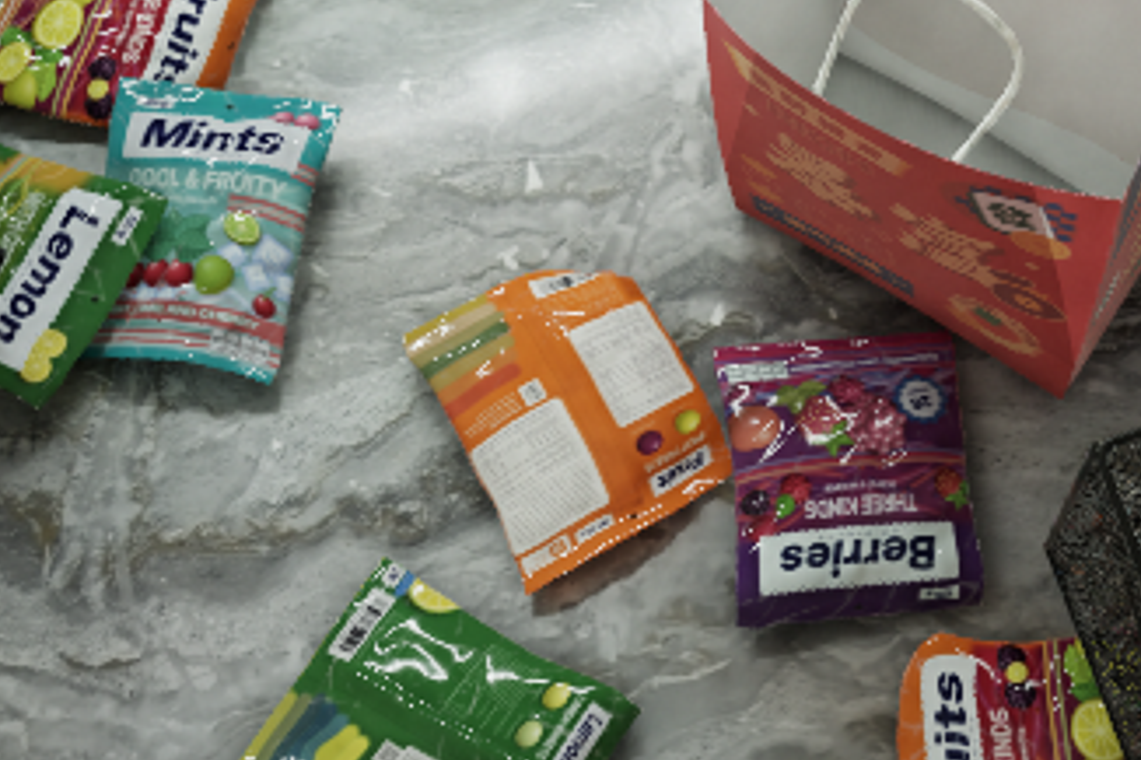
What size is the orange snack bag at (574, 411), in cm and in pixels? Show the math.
Real span ≈ 15.0 cm
Endpoints: (508, 280), (634, 531)
Span in the image = √((634 - 508)² + (531 - 280)²) = 281 px
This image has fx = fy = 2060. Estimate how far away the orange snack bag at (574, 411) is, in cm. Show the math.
Distance from the camera = focal length × real span / span in the image = 2060 × 15.0 / 281 = 110.0 cm
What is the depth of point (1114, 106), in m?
1.052
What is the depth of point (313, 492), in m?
1.065
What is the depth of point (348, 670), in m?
1.000
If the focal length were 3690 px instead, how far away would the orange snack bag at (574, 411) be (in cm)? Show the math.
Distance from the camera = focal length × real span / span in the image = 3690 × 15.0 / 281 = 197.0 cm
